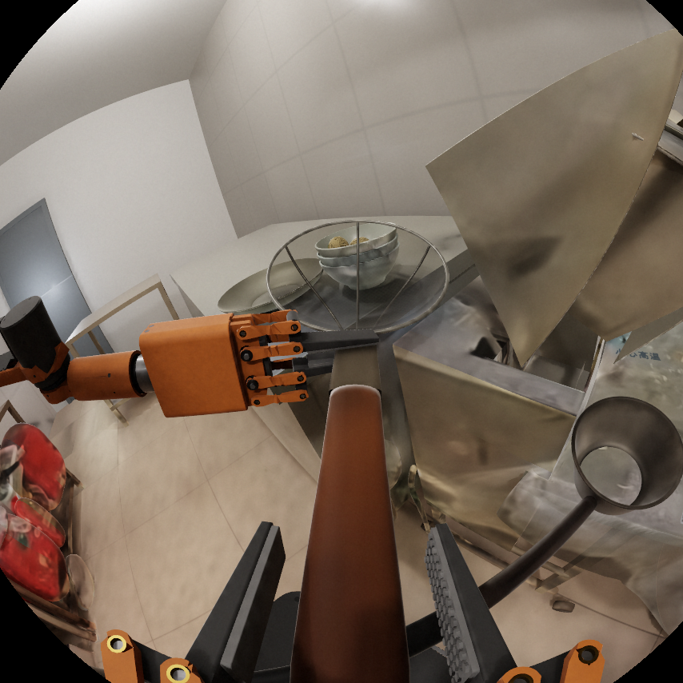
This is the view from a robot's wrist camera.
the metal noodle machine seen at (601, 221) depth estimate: 16.0 cm
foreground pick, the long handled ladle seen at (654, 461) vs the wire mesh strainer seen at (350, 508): The wire mesh strainer
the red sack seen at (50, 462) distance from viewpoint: 102.7 cm
